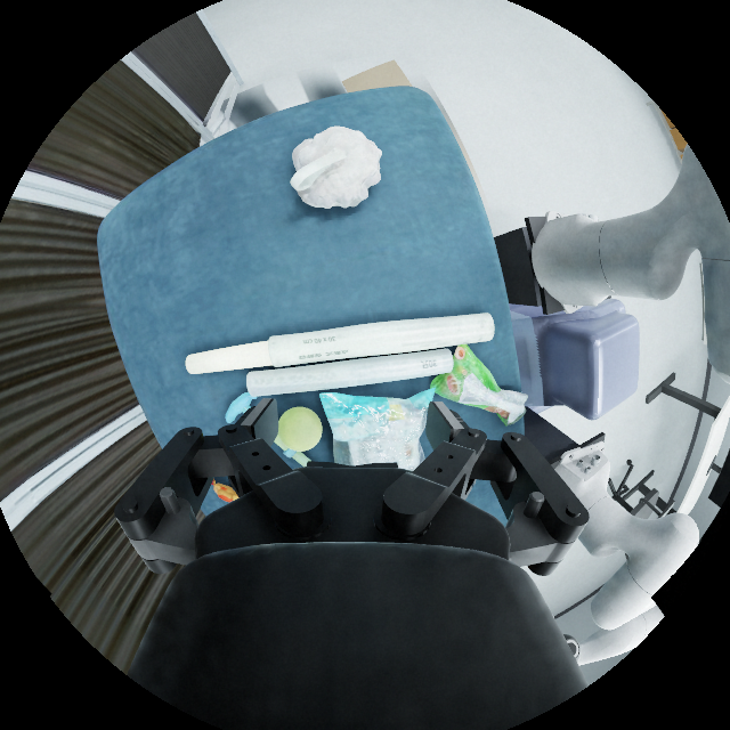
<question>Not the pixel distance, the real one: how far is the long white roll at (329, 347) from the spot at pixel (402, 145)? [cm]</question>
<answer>Approximately 33.8 cm.</answer>
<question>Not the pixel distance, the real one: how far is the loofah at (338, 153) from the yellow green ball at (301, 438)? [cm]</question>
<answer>Approximately 37.5 cm.</answer>
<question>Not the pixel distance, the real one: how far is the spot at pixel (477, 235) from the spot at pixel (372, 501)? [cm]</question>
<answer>Approximately 41.6 cm.</answer>
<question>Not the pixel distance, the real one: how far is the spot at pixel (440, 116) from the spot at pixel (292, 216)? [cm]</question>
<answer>Approximately 30.9 cm.</answer>
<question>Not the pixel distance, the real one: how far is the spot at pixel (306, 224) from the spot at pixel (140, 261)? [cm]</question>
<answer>Approximately 31.8 cm.</answer>
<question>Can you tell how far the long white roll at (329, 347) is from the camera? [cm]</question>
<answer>Approximately 36.1 cm.</answer>
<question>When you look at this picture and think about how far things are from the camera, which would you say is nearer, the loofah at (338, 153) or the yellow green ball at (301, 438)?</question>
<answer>The loofah.</answer>
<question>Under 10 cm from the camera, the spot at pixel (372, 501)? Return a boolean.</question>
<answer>True</answer>
